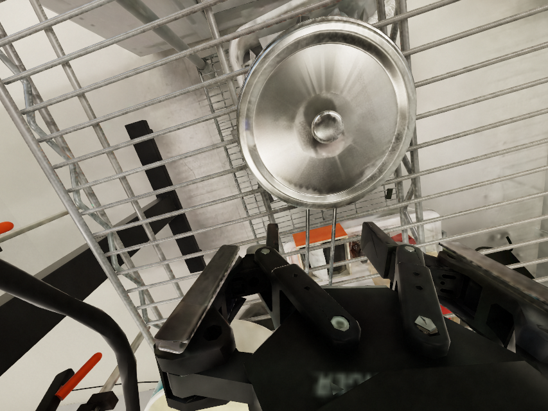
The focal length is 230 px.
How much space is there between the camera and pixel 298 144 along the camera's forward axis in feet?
0.425

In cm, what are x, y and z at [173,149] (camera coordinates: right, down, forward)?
(-39.4, -21.9, 87.0)

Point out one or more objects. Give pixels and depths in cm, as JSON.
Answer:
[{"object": "silver lidded pot", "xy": [369, 25], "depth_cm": 11.2}, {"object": "silver lidded saucepan", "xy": [320, 81], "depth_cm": 11.9}]

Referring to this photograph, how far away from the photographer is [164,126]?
33.17 inches

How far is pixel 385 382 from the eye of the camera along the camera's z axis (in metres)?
0.039

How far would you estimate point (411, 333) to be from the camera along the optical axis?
6.8 centimetres

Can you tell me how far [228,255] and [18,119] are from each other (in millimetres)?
180

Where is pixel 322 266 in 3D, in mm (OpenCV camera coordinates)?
(41, 52, 194)

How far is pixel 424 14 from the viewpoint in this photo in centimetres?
73.5

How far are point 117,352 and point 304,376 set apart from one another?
61mm

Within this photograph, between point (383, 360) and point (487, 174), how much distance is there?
116.9 cm

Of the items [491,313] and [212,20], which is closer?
[491,313]

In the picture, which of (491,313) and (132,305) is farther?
(132,305)

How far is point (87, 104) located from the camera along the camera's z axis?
0.514 ft

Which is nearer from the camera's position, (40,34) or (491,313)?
(491,313)

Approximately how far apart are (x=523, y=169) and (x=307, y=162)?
1.214 meters

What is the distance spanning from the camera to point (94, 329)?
6.6 cm

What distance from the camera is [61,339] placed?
47.11 inches
